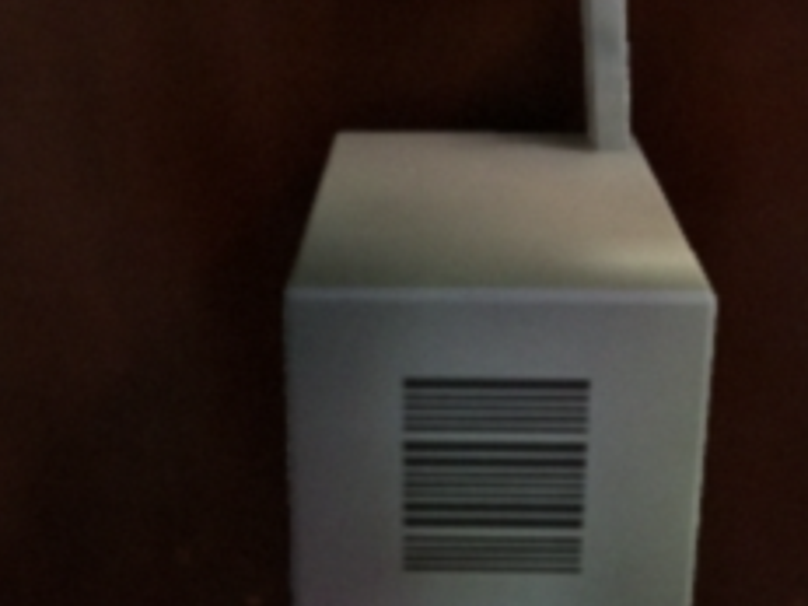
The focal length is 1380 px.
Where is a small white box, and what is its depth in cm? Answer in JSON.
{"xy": [435, 520], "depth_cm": 12.3}
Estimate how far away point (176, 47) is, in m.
0.167
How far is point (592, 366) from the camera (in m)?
0.118
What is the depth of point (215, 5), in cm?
16.5
